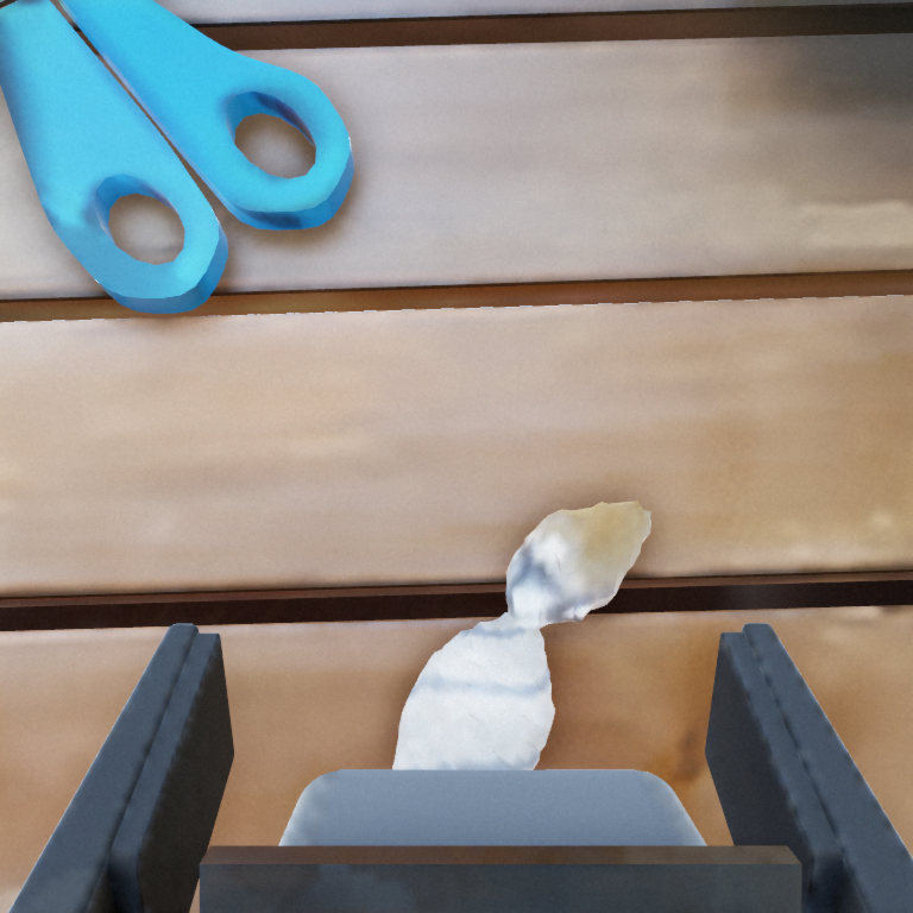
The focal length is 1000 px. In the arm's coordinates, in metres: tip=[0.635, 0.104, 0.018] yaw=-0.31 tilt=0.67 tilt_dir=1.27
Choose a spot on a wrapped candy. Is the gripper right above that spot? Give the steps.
Wrapped candy: pixel (448, 728)
Where the gripper would land: (468, 694)
Error right in the image ≈ -0.004 m
Error up in the image ≈ -0.005 m
Image right, in the arm's axes = (cos(yaw), sin(yaw)) = (cos(-0.31), sin(-0.31)) = (0.952, -0.305)
Image up, in the arm's axes = (-sin(yaw), cos(yaw)) = (0.305, 0.952)
Move = error right × image right + error up × image up = -0.004 × (0.952, -0.305) + (-0.005) × (0.305, 0.952) = (-0.005, -0.004) m
New position = tip + move = (0.635, 0.104) + (-0.005, -0.004) = (0.630, 0.100) m
Distance to move = √((-0.005)² + (-0.004)²) = 0.006 m
Lined up (within 0.02 m)? 0.006 < 0.02, so yes
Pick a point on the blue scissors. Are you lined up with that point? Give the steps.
Blue scissors: pixel (105, 137)
Where the gripper would land: (468, 694)
Error right in the image ≈ -0.073 m
Error up in the image ≈ 0.110 m
Image right, in the arm's axes = (cos(yaw), sin(yaw)) = (cos(-0.31), sin(-0.31)) = (0.952, -0.305)
Image up, in the arm's axes = (-sin(yaw), cos(yaw)) = (0.305, 0.952)
Move = error right × image right + error up × image up = -0.073 × (0.952, -0.305) + 0.110 × (0.305, 0.952) = (-0.036, 0.127) m
New position = tip + move = (0.635, 0.104) + (-0.036, 0.127) = (0.599, 0.231) m
Distance to move = √((-0.036)² + 0.127²) = 0.132 m
Lined up (within 0.02 m)? 0.132 ≥ 0.02, so no
